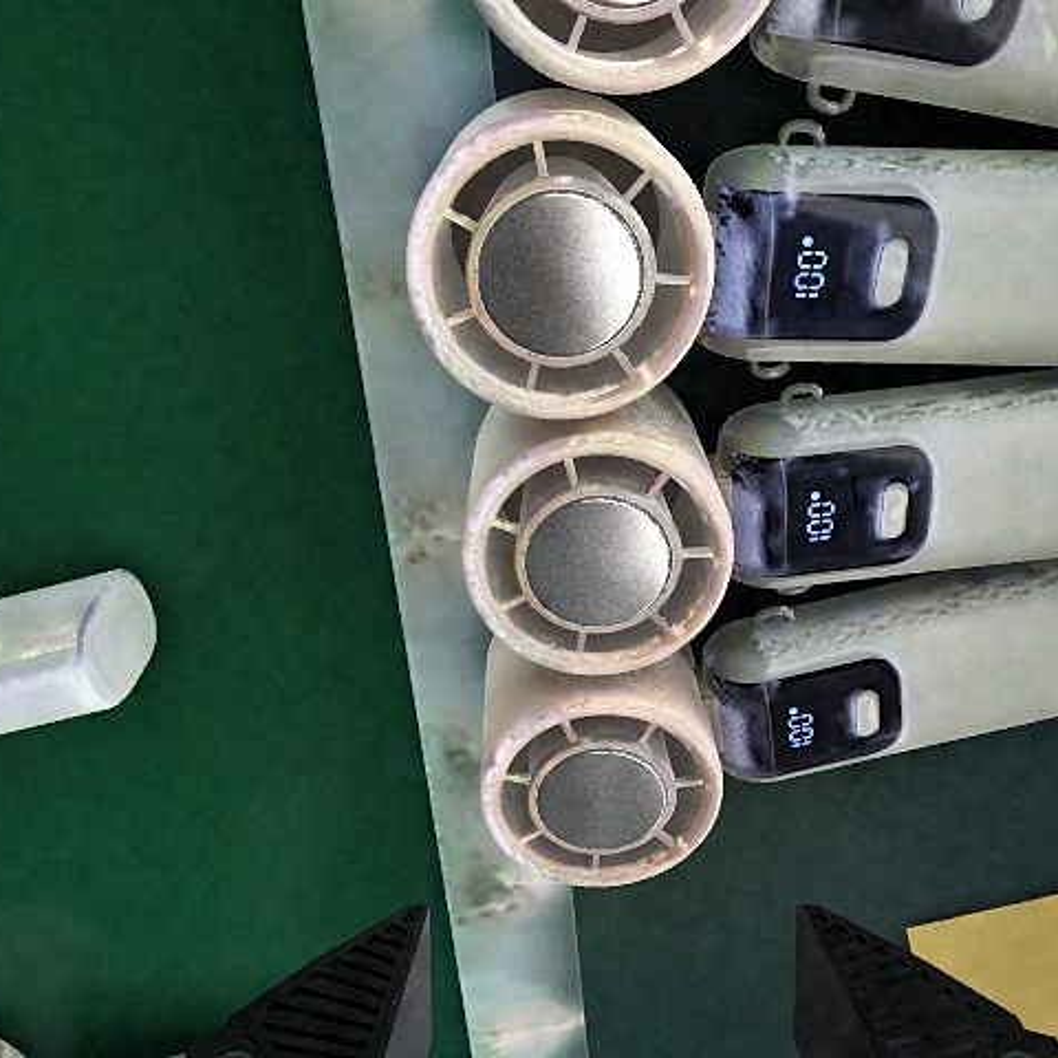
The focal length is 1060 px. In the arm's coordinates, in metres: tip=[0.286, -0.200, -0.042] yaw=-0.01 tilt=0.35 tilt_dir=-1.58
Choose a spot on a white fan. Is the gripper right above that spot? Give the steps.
White fan: at (78, 644)
Where the gripper would land: (605, 828)
Gap right in the image ≈ -0.123 m
Gap up in the image ≈ 0.034 m
Image right, in the arm's axes = (cos(yaw), sin(yaw)) = (cos(-0.01), sin(-0.01)) = (1.000, -0.010)
Image up, in the arm's axes = (-sin(yaw), cos(yaw)) = (0.010, 1.000)
Move = gap right × image right + gap up × image up = -0.123 × (1.000, -0.010) + 0.034 × (0.010, 1.000) = (-0.123, 0.035) m
Goal = tip + move = (0.286, -0.200) + (-0.123, 0.035) = (0.163, -0.165) m
Distance to move = √((-0.123)² + 0.035²) = 0.128 m
Lined up (within 0.02 m)? 0.128 ≥ 0.02, so no
